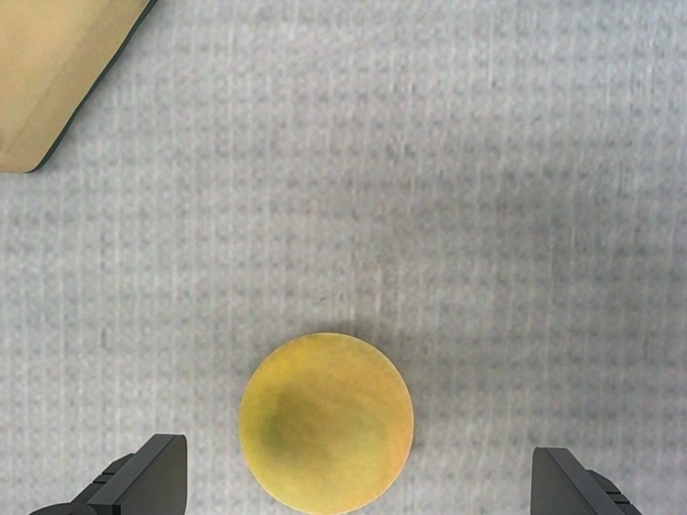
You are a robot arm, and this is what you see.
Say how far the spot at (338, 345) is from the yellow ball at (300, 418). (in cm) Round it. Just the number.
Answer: 3
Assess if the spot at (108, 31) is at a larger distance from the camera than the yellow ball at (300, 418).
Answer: Yes.
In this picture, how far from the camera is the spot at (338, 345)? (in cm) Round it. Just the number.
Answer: 19
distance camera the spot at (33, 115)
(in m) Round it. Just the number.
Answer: 0.20
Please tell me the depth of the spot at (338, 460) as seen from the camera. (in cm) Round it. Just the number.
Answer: 17
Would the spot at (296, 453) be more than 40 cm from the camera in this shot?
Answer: No.
